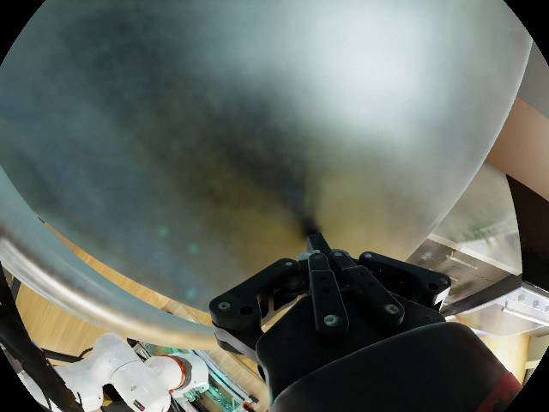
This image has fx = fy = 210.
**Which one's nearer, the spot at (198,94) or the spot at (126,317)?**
the spot at (198,94)

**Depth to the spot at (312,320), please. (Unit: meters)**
0.074m

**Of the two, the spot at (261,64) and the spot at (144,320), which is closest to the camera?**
the spot at (261,64)

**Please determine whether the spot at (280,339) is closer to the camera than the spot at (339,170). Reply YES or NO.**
YES

